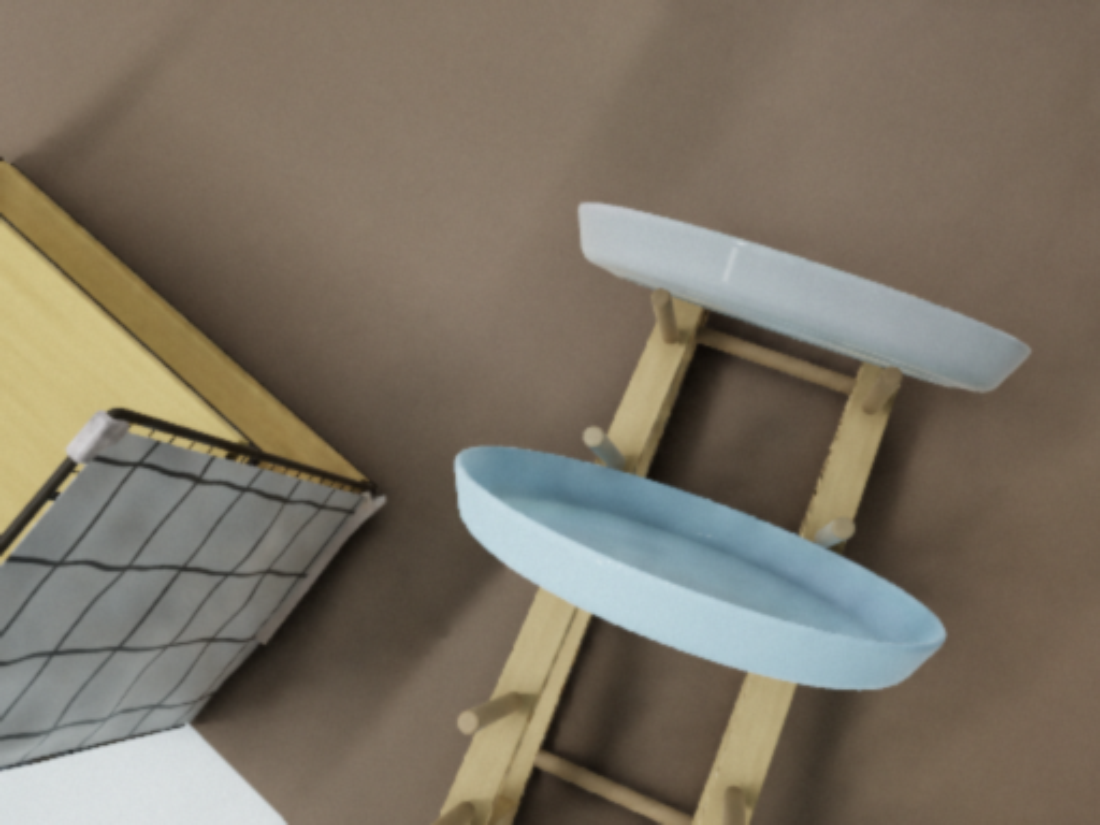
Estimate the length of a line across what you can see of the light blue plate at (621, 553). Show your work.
True size ~ 15.9 cm
Edge pixels: (455, 485), (925, 661)
Size in the image = sqrt((925 - 455)**2 + (661 - 485)**2) = 502 px
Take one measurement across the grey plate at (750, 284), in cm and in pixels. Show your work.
True size ~ 16.5 cm
Edge pixels: (580, 225), (1013, 370)
Size in the image = sqrt((1013 - 580)**2 + (370 - 225)**2) = 457 px
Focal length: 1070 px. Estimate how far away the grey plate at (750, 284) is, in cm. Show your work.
Depth = focal length * true size / size in the image = 1070 * 16.5 / 457 = 38.6 cm
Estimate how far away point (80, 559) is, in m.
0.358
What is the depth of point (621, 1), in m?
0.585
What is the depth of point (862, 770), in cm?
50.0
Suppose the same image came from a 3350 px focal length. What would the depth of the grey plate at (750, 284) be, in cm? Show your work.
Depth = focal length * true size / size in the image = 3350 * 16.5 / 457 = 121.0 cm
